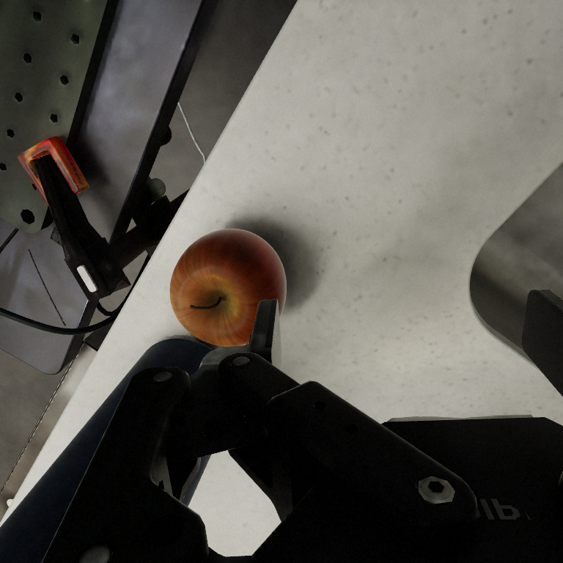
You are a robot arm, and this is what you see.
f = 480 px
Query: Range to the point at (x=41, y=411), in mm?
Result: Roughly 1689 millimeters from the viewpoint.
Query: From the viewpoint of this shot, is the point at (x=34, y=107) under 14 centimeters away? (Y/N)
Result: N
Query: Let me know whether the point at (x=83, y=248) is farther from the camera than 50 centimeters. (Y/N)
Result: N
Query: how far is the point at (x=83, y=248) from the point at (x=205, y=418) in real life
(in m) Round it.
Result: I get 0.23 meters.
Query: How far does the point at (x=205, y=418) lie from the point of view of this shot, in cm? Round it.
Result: Somewhere near 11 centimeters.
